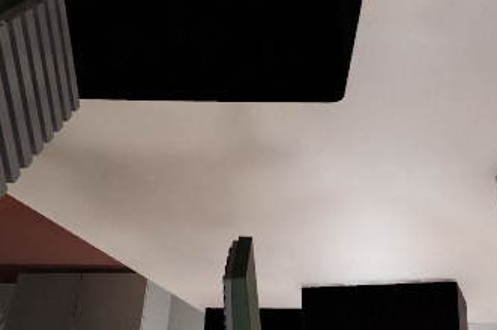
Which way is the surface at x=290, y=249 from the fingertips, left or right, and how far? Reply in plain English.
1.1 cm left, roughly.
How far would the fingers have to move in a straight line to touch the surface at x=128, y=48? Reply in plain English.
Around 9.0 cm, I'd say.
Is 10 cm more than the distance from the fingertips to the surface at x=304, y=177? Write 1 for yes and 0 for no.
0
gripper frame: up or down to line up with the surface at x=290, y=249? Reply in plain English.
The gripper should go down.
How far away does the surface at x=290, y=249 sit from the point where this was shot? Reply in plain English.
Approximately 51.0 cm.
